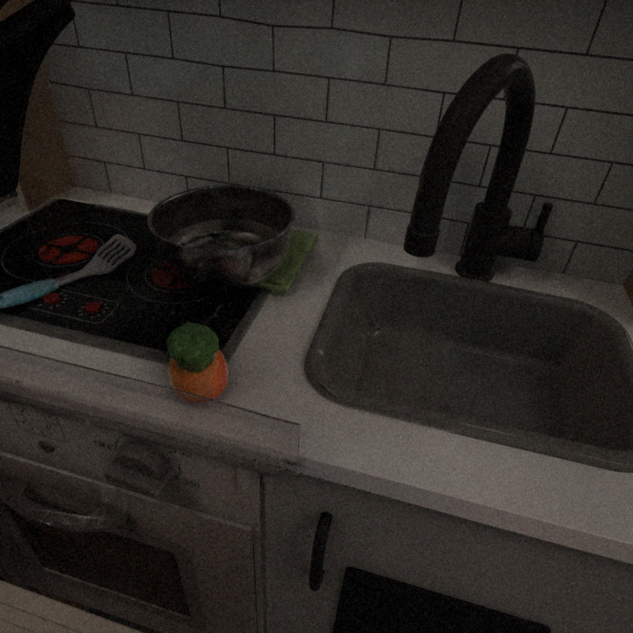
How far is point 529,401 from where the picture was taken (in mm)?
414

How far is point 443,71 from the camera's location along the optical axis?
1.275 feet

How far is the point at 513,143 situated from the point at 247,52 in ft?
0.792

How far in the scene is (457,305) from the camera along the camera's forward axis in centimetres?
44.4

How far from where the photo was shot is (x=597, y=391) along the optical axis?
378 millimetres

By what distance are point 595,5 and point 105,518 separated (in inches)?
21.50

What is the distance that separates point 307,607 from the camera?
1.397 feet

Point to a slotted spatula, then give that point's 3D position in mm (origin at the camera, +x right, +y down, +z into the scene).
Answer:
[7,297], at (-235, -15, 361)

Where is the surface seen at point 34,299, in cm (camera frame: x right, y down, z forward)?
(-22.1, -1.3, 37.2)

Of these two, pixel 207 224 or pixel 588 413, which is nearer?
pixel 588 413

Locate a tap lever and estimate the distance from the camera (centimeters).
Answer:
[536, 243], 41.3 centimeters

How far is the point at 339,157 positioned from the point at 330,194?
0.039 metres

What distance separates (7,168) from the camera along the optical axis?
29.9 cm

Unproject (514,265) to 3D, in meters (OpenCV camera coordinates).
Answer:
(0.197, -0.050, 0.471)

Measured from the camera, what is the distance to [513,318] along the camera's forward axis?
436 millimetres

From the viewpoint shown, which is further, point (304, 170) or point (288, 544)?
point (304, 170)

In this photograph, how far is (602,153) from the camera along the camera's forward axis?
15.50 inches

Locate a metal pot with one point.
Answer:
(244, 232)

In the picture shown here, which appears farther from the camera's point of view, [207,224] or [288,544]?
[207,224]

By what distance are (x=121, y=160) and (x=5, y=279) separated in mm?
192
